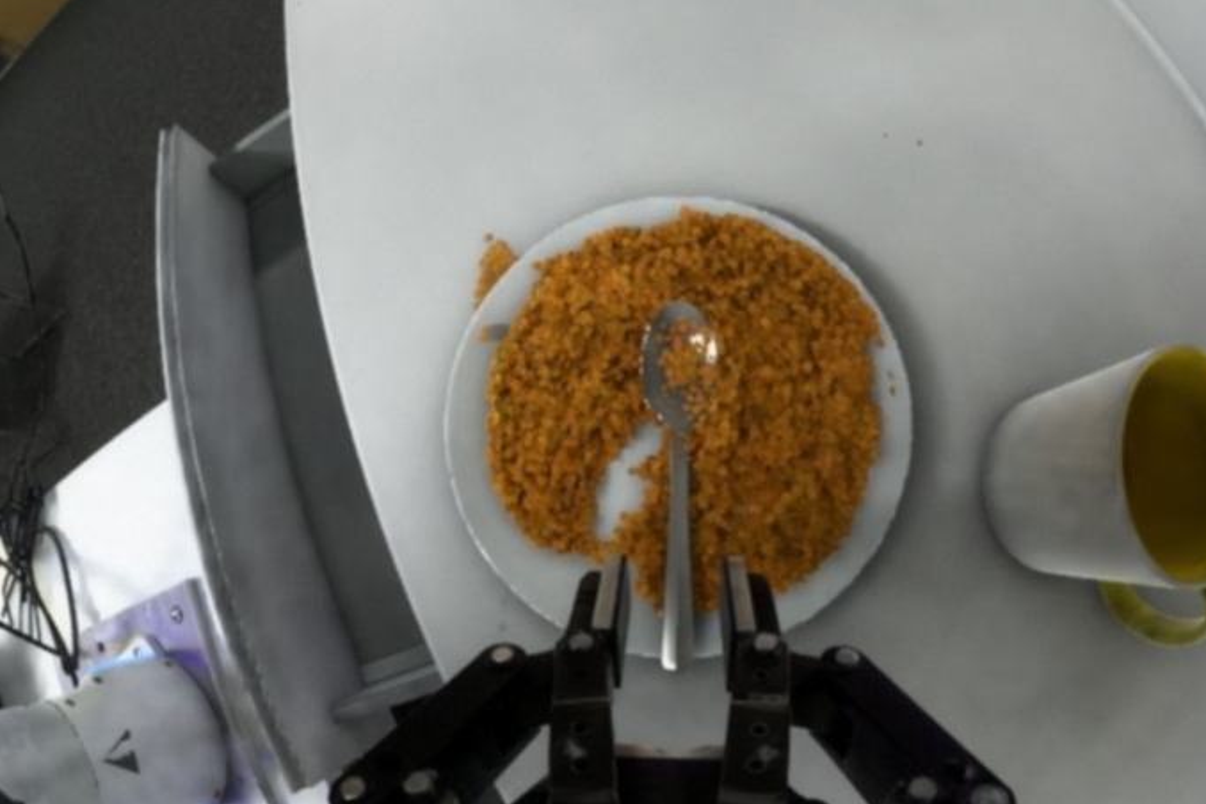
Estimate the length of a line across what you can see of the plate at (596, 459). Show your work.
Actual size ≈ 18.9 cm
Edges: (457, 501), (898, 350)
Size in pixels = √((898 − 457)² + (501 − 350)²) = 466 px
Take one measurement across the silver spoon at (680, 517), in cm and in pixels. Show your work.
Actual size ≈ 14.6 cm
Edges: (680, 300), (680, 673)
Size in pixels = 673 − 300 = 373 px
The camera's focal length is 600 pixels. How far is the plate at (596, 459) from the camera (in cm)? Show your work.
Depth = focal length × actual size ÷ size in pixels = 600 × 18.9 ÷ 466 = 24.3 cm
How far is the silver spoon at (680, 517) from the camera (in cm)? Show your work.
Depth = focal length × actual size ÷ size in pixels = 600 × 14.6 ÷ 373 = 23.5 cm
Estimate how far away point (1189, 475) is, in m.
0.186
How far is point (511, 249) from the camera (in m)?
0.261
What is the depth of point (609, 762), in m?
0.095
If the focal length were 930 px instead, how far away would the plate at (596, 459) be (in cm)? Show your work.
Depth = focal length × actual size ÷ size in pixels = 930 × 18.9 ÷ 466 = 37.7 cm
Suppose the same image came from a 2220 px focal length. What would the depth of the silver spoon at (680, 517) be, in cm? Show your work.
Depth = focal length × actual size ÷ size in pixels = 2220 × 14.6 ÷ 373 = 86.9 cm
